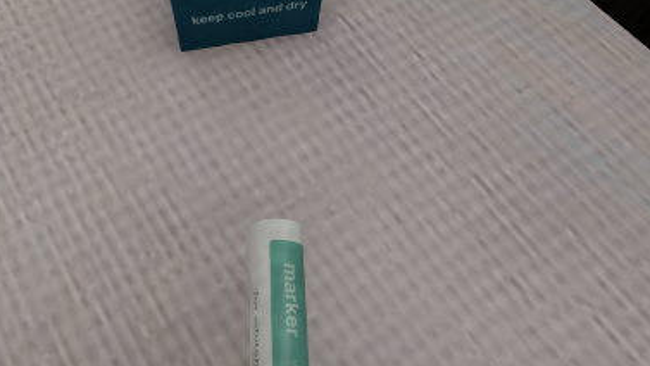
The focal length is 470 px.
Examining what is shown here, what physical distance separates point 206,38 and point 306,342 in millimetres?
226

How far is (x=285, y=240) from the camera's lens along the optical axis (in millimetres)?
142

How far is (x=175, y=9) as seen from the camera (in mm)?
269

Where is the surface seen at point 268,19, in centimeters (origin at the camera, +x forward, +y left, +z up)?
(30.0, 3.8, 10.3)

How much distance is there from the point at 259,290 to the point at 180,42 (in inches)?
8.35

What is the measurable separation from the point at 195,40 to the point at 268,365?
23.1cm

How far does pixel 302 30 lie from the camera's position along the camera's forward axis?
31.8 centimetres

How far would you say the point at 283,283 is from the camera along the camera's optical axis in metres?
0.136

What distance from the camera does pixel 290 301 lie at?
0.135 m

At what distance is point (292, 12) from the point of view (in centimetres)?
30.2

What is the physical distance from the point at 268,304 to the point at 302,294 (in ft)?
0.037

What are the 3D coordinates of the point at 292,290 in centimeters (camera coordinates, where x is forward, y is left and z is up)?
(13.6, 1.0, -3.1)

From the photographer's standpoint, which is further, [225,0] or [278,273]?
[225,0]

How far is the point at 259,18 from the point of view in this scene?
0.296 m

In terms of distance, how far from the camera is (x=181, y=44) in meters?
0.295

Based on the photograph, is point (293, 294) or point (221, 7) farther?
point (221, 7)

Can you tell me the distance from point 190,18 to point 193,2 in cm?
1.2

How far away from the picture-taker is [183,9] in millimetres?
271

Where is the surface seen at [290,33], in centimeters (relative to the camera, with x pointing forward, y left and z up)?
(31.8, 2.5, 9.9)
